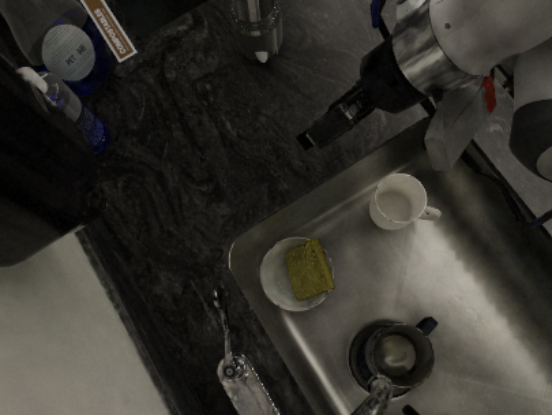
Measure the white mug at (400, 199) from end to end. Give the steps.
Physical size ~ 9.3 cm
Opposite edges: (369, 207), (426, 194)
Size in pixels = sqrt((426 - 369)**2 + (207 - 194)**2) = 58 px
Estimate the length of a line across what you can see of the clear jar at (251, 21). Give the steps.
Physical size ~ 7.0 cm
Opposite edges: (231, 24), (280, 18)
Size in pixels = sqrt((280 - 231)**2 + (24 - 18)**2) = 49 px
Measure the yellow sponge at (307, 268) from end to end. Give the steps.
Physical size ~ 8.6 cm
Opposite edges: (299, 244), (317, 295)
Size in pixels = sqrt((317 - 299)**2 + (295 - 244)**2) = 54 px
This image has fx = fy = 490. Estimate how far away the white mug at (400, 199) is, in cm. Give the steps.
Distance from the camera = focal length * physical size / size in pixels = 490 * 9.3 / 58 = 78.6 cm
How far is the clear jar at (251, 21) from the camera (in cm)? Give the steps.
Distance from the camera = focal length * physical size / size in pixels = 490 * 7.0 / 49 = 70.0 cm
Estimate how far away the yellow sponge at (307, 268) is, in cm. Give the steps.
Distance from the camera = focal length * physical size / size in pixels = 490 * 8.6 / 54 = 78.0 cm
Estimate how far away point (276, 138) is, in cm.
72.9
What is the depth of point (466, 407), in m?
0.754
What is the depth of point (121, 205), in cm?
72.1
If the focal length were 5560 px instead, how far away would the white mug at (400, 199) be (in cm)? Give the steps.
Distance from the camera = focal length * physical size / size in pixels = 5560 * 9.3 / 58 = 891.5 cm
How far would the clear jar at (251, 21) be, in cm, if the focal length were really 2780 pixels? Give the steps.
Distance from the camera = focal length * physical size / size in pixels = 2780 * 7.0 / 49 = 397.1 cm
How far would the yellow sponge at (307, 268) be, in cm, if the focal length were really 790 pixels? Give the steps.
Distance from the camera = focal length * physical size / size in pixels = 790 * 8.6 / 54 = 125.8 cm
